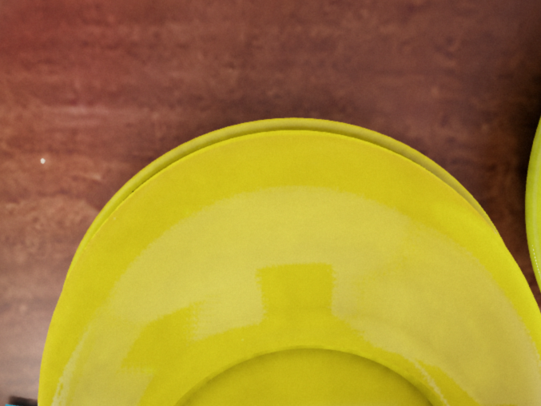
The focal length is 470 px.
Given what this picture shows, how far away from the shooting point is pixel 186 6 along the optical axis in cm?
14.3

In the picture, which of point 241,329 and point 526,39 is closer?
point 241,329

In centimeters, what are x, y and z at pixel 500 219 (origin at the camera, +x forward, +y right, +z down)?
(15.4, 7.6, 0.5)

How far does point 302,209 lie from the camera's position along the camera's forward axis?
73 millimetres

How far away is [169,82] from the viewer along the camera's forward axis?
14.7 centimetres

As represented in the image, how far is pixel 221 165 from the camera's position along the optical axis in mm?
86

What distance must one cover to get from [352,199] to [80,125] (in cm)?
10.7

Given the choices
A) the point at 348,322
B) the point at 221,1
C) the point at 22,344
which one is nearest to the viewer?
the point at 348,322

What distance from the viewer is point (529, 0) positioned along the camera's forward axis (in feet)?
0.46

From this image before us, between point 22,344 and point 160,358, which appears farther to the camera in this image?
point 22,344

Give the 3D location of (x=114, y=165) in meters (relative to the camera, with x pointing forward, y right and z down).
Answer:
(0.152, -0.050, -0.012)

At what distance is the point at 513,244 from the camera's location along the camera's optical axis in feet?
0.51

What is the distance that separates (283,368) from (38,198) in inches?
4.62

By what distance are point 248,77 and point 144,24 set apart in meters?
0.04

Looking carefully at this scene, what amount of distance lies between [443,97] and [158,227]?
0.350ft

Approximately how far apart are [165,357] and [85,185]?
99 mm

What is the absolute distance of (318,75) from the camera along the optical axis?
0.15m

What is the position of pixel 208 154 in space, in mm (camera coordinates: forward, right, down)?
(94, -12, -10)

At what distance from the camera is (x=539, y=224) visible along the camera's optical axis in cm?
13.6

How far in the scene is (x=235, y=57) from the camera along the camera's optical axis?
0.477ft

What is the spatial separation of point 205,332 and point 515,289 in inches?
2.05

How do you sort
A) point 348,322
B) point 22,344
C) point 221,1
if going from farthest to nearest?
point 22,344, point 221,1, point 348,322

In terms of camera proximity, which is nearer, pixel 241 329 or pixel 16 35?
pixel 241 329
